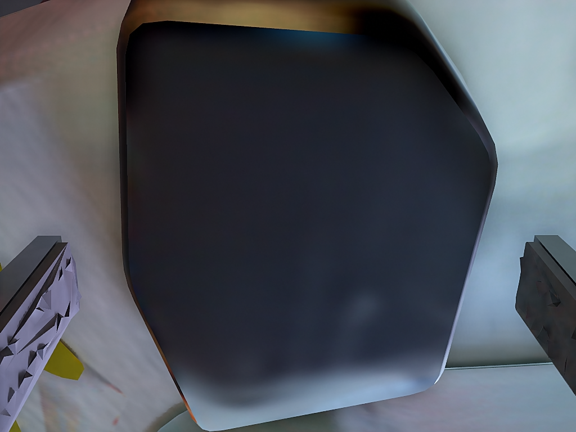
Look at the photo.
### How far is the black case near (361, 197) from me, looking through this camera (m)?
Approximately 0.11 m.

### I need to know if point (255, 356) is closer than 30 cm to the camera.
Yes

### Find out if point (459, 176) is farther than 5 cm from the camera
Yes

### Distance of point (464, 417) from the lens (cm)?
I'd say 17 cm.

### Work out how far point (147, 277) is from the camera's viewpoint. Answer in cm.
12 cm or so.

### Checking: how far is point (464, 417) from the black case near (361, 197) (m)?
Approximately 0.09 m.

